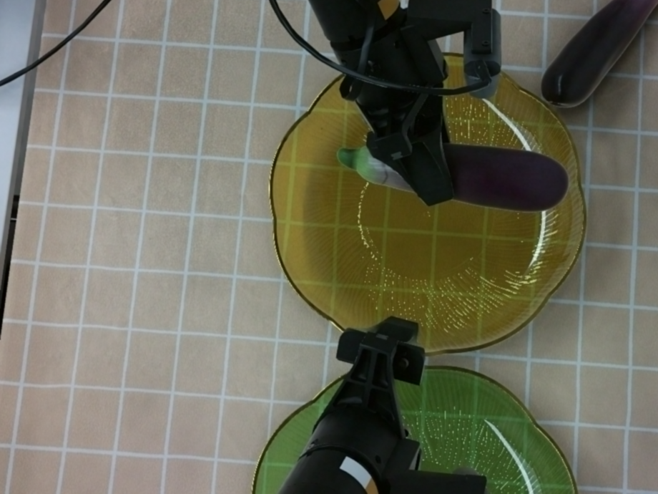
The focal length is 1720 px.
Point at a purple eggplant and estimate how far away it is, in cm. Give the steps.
Position in the image: (473, 169)
Edges: (500, 209), (507, 147)
Apparent size = √((507 − 500)² + (209 − 147)²) = 62 px
Actual size ≈ 4.5 cm
Distance from the camera = focal length × actual size / apparent size = 1720 × 4.5 / 62 = 124.8 cm
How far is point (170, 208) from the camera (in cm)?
139.0
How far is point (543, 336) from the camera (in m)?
1.35
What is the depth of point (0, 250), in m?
1.39
